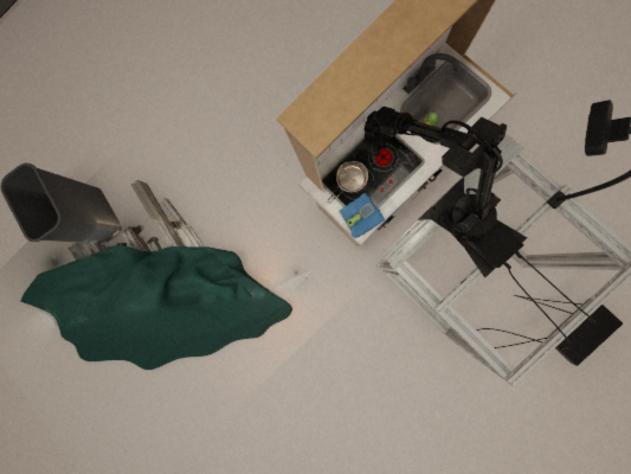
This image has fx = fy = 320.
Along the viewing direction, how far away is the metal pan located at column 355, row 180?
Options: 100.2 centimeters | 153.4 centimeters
100.2 centimeters
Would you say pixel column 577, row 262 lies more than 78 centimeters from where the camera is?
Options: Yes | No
Yes
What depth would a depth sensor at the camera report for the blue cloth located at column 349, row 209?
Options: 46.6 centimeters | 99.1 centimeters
99.1 centimeters
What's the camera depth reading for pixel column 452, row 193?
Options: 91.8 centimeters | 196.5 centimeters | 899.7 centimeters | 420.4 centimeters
91.8 centimeters
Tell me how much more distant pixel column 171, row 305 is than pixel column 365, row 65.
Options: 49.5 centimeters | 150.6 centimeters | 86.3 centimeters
86.3 centimeters
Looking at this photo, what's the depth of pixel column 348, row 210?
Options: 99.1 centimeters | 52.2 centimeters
99.1 centimeters
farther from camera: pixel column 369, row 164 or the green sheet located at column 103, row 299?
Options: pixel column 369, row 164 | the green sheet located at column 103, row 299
the green sheet located at column 103, row 299
